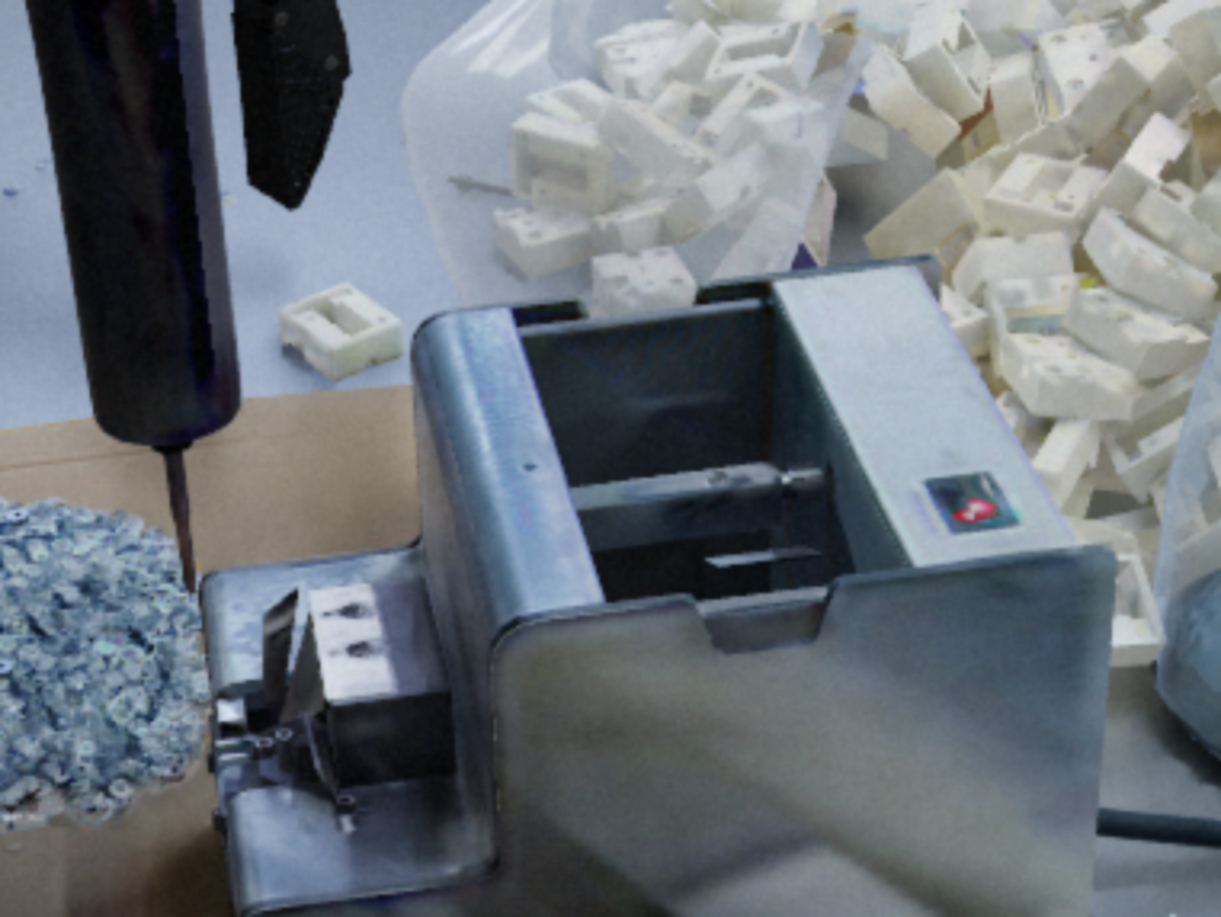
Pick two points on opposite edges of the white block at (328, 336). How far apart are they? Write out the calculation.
True size ≈ 3.4 cm
Edges: (295, 349), (390, 313)
Size in pixels = √((390 - 295)² + (349 - 313)²) = 102 px
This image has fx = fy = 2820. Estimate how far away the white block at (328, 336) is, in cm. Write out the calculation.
Depth = focal length × true size / size in pixels = 2820 × 3.4 / 102 = 94.0 cm
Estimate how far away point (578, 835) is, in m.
0.58
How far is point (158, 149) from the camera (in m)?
0.56
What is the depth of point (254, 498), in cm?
85.6
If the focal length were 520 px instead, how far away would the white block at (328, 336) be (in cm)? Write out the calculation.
Depth = focal length × true size / size in pixels = 520 × 3.4 / 102 = 17.3 cm
